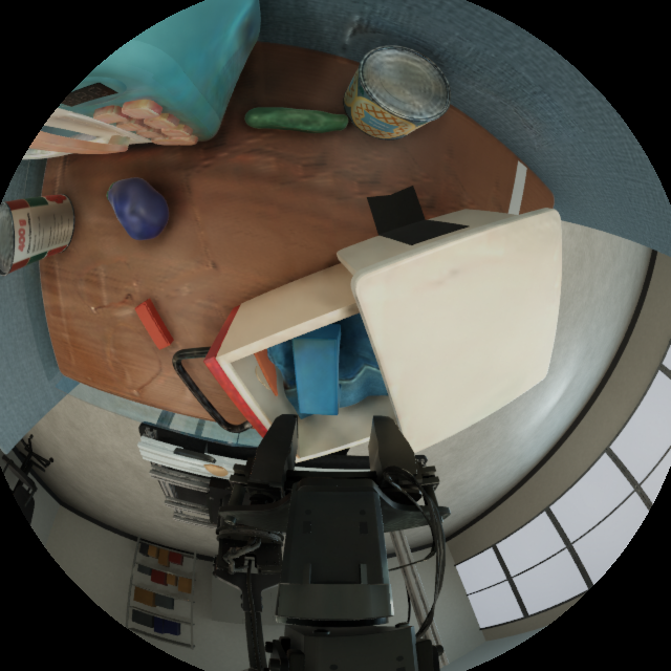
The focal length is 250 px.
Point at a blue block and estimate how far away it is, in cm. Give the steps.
Pixel: (325, 387)
Edge pixels: (294, 370), (338, 369)
Size in the image = sqrt((338 - 294)**2 + (370 - 369)**2) = 44 px
Real size ~ 2.9 cm
Distance = focal length * real size / size in the image = 250 * 2.9 / 44 = 16.5 cm
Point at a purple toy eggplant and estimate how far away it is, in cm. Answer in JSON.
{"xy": [137, 213], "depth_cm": 11.8}
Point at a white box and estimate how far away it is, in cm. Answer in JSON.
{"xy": [437, 356], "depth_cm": 13.1}
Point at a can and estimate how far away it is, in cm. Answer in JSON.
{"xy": [416, 98], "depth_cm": 10.1}
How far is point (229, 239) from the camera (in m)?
0.176
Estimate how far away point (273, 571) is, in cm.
22.0
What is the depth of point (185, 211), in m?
0.157
